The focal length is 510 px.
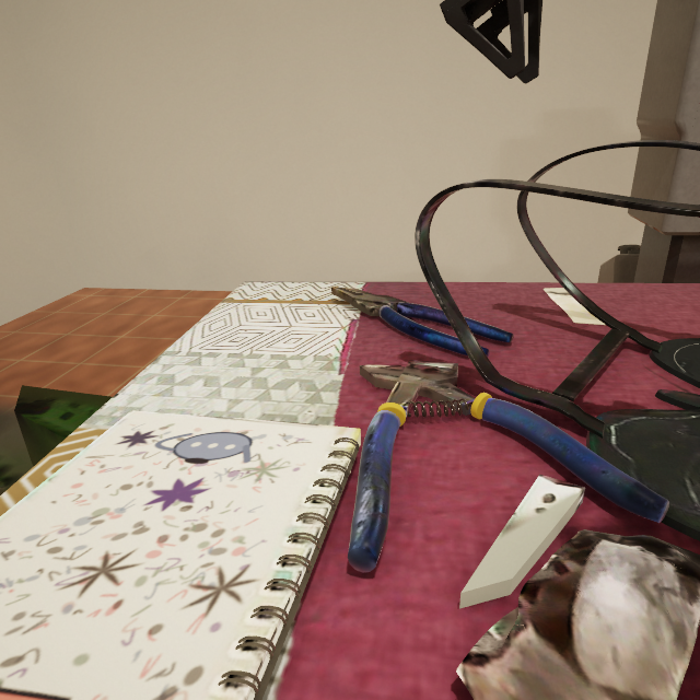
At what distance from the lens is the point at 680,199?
0.625 metres

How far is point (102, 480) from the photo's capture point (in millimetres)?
270

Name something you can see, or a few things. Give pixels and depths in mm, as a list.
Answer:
- blue handled pliers (380, 439): 284 mm

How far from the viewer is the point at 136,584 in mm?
206

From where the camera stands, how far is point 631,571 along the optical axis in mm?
184

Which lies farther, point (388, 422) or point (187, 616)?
point (388, 422)

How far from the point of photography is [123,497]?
0.844ft

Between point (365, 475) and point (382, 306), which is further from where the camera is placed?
point (382, 306)

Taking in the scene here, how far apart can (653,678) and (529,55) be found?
524 mm

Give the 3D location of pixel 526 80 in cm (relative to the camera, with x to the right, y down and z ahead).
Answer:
(17.5, -26.7, 50.8)

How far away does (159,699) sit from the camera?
16.4cm

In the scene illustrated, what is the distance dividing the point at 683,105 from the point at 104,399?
131.3 cm

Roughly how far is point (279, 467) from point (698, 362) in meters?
0.322

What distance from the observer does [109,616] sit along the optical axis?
0.633 feet

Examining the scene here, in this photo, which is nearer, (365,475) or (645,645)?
(645,645)

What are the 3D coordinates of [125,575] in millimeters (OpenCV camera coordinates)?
(-92, 92, 210)

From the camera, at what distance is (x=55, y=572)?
0.702 feet

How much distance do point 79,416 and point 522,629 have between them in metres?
1.292
